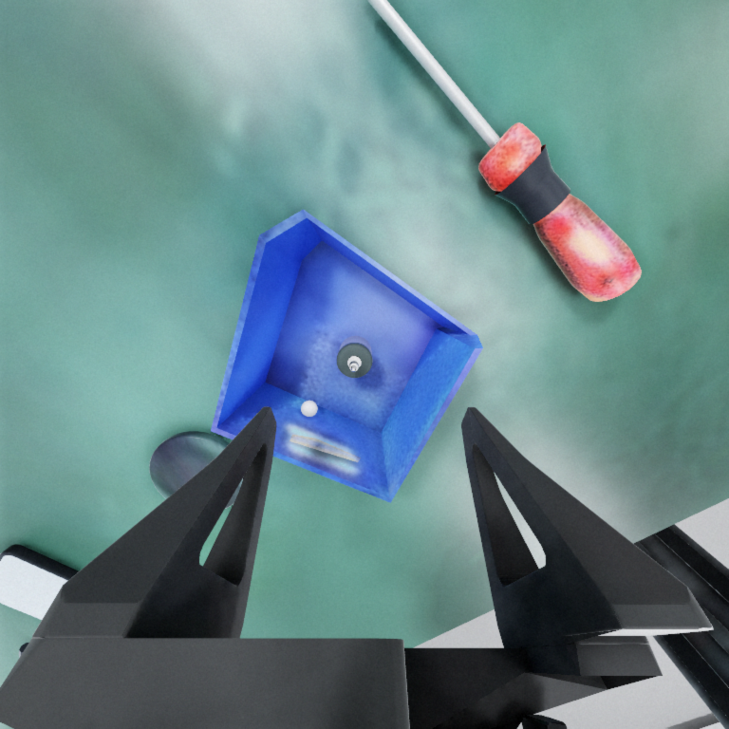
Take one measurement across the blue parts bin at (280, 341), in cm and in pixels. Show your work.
Actual size: about 11.4 cm
Edges: (240, 310), (435, 426)
Size in pixels = sqrt((435 - 240)^2 + (426 - 310)^2) = 227 px
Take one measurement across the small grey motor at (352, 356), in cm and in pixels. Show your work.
Actual size: about 2.0 cm
Edges: (337, 356), (371, 356)
Size in pixels = 371 - 337 = 34 px
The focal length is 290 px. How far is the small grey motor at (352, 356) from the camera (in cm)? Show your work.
Depth = focal length * actual size / size in pixels = 290 * 2.0 / 34 = 17.1 cm
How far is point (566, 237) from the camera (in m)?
0.151
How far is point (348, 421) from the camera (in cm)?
20.5
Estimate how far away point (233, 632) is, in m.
0.097
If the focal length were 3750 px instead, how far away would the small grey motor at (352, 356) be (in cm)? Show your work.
Depth = focal length * actual size / size in pixels = 3750 * 2.0 / 34 = 220.6 cm
